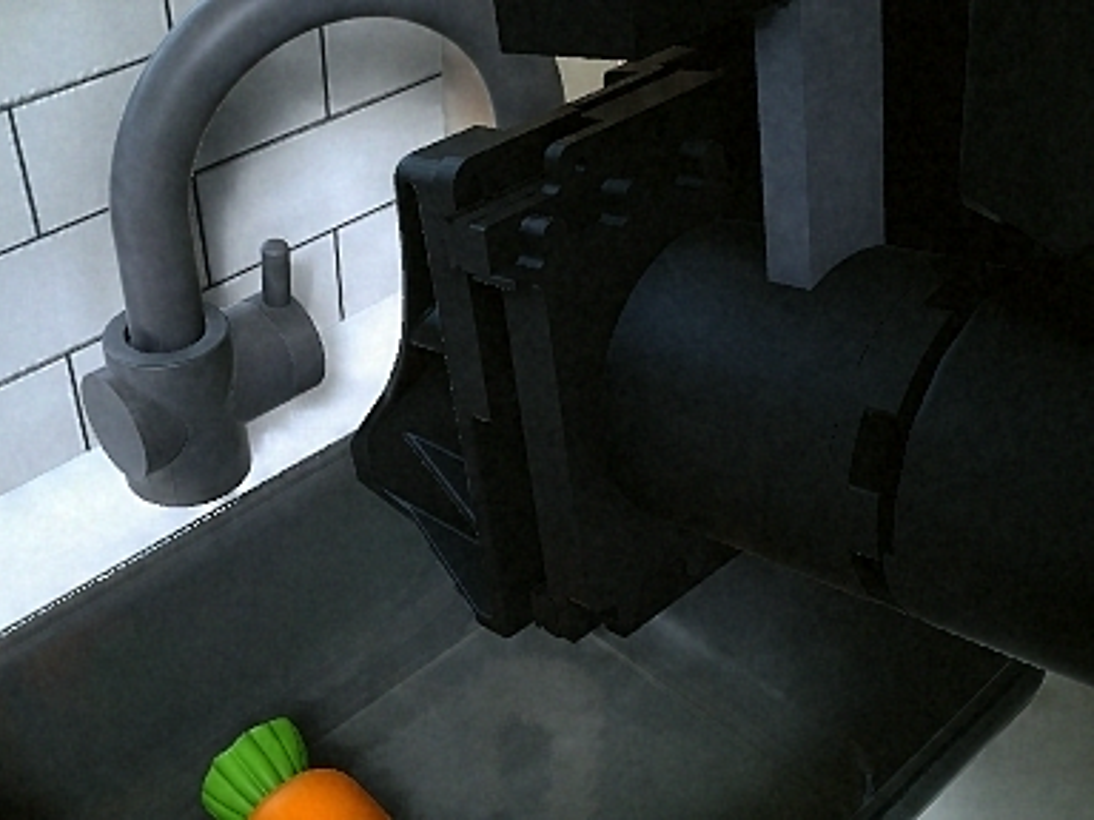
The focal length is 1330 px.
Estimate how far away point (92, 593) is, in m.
0.337
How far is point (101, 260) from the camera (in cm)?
36.7
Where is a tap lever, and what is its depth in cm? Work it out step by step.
Pixel: (274, 283)
Endpoints: (262, 266), (305, 392)
Size in pixels = √((305 − 262)² + (392 − 266)²) = 133 px
True size ≈ 3.9 cm
Distance from the camera = focal length × true size / size in pixels = 1330 × 3.9 / 133 = 39.0 cm
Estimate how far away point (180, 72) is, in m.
0.308
